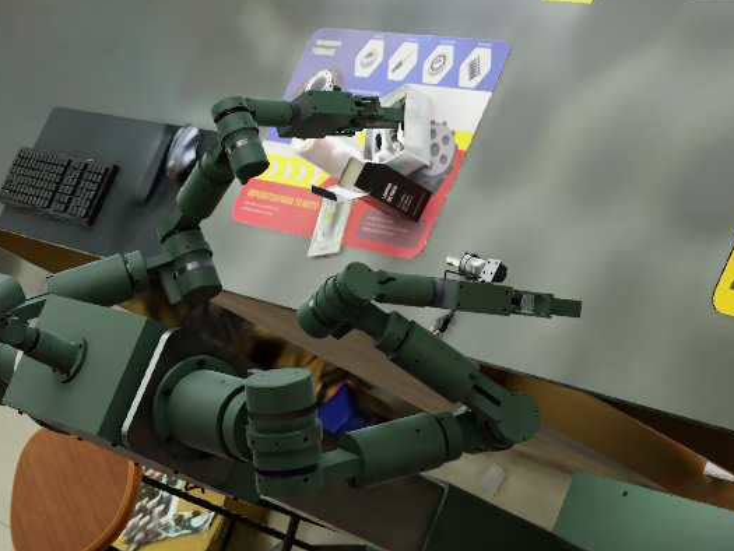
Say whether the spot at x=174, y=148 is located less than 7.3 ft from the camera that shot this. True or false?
False.
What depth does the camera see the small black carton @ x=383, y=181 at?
10.9 ft.
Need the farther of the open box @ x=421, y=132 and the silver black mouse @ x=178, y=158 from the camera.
The silver black mouse.
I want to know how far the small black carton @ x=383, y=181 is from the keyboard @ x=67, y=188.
3.8 ft.
